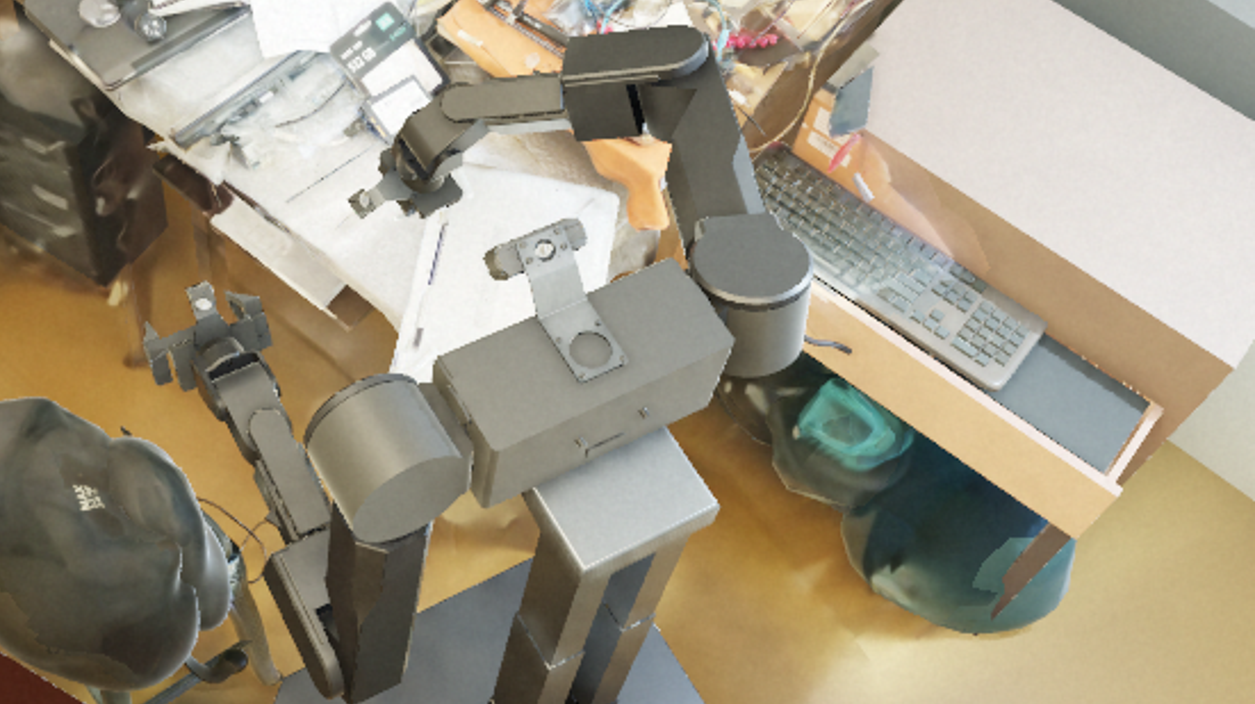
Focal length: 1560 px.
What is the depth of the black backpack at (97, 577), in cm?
192.6
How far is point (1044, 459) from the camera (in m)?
2.007
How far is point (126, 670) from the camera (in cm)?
190.5
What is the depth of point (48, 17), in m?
2.121
